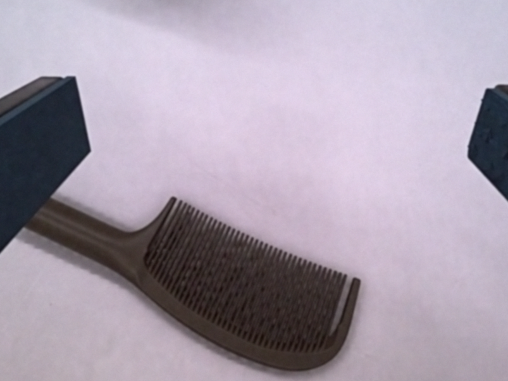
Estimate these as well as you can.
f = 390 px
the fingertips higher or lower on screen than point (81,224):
higher
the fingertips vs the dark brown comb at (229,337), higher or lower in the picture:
higher
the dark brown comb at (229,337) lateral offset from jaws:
left by 1.8 cm
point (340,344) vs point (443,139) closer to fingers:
point (340,344)
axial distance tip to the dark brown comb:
2.9 cm
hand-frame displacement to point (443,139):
right by 9.8 cm, down by 6.1 cm, forward by 11.6 cm
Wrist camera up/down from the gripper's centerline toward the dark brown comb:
down
